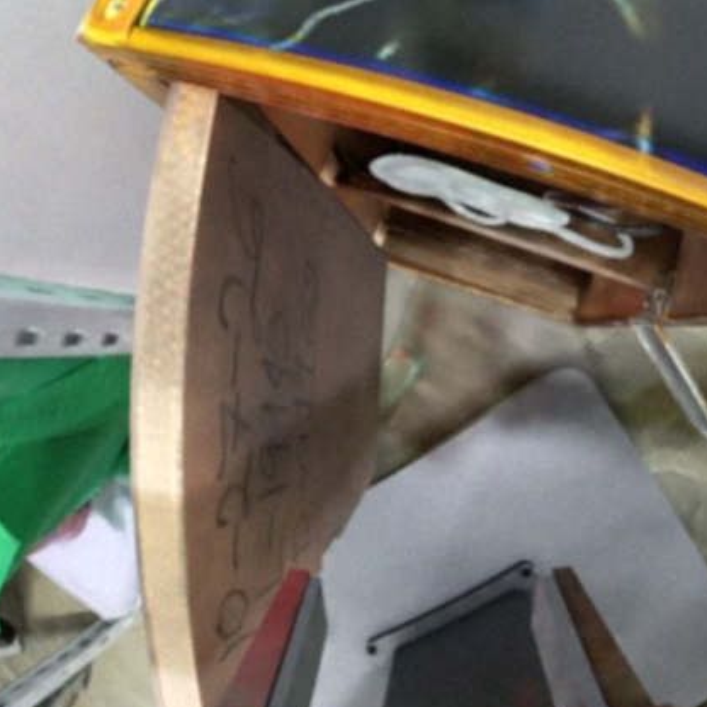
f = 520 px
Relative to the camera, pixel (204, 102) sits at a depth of 0.12 m.
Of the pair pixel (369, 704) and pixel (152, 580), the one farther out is pixel (369, 704).
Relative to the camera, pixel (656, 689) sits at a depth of 0.45 m.
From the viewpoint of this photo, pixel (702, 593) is 0.44 m away.
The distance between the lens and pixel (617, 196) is 0.09 m.
